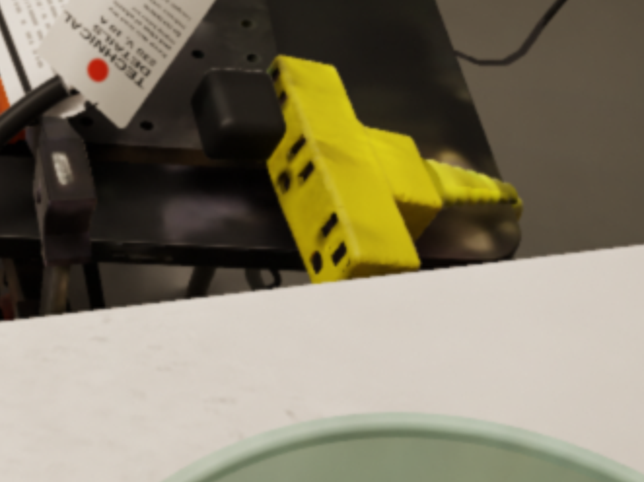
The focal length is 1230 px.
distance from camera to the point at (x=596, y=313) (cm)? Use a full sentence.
Along the camera's viewing axis, the point at (x=596, y=313) is 40.7 cm out.
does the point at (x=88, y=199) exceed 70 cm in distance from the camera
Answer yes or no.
No.
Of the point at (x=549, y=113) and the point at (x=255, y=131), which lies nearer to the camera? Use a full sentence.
Of the point at (x=549, y=113) and the point at (x=255, y=131), the one in front from the camera's view is the point at (x=255, y=131).
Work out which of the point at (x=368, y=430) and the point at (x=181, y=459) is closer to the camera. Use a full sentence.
Between the point at (x=368, y=430) and the point at (x=181, y=459), the one closer to the camera is the point at (x=368, y=430).
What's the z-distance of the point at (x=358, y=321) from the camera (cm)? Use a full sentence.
Looking through the camera, the point at (x=358, y=321) is about 38.2 cm away.
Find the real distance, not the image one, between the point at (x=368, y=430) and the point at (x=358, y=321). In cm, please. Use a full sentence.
Going straight from the point at (x=368, y=430) to the point at (x=358, y=321) covers 13.9 cm.
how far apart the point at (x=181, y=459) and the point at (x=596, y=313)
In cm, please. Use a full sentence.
The vector from the point at (x=181, y=459) to the point at (x=596, y=313) has a length of 15.0 cm.
